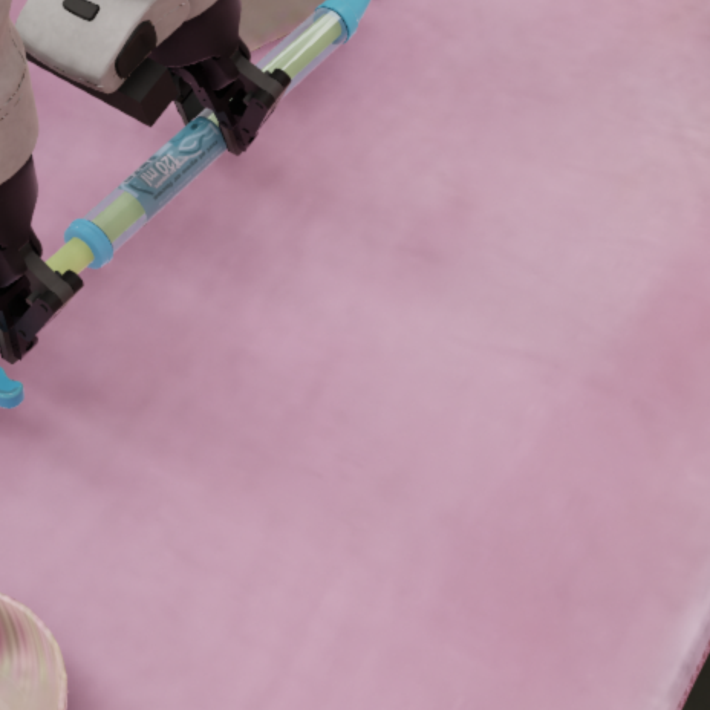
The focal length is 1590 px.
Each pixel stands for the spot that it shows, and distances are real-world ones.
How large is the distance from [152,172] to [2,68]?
0.826 ft

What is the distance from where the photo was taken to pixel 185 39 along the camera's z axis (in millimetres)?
877

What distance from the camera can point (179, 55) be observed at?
2.916 ft

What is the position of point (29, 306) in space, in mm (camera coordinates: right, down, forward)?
(-180, -27, 878)

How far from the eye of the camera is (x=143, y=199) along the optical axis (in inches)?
38.06

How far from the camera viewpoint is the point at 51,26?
0.83 meters

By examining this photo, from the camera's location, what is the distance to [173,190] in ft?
3.23

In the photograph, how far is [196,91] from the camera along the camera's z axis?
0.95 m

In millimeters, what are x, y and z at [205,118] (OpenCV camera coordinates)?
(-95, -150, 1008)

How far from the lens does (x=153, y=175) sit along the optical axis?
3.200ft

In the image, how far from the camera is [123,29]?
2.693 feet

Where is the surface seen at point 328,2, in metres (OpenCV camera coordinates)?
(-0.018, -0.241, 1.084)

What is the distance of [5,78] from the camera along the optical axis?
28.80 inches
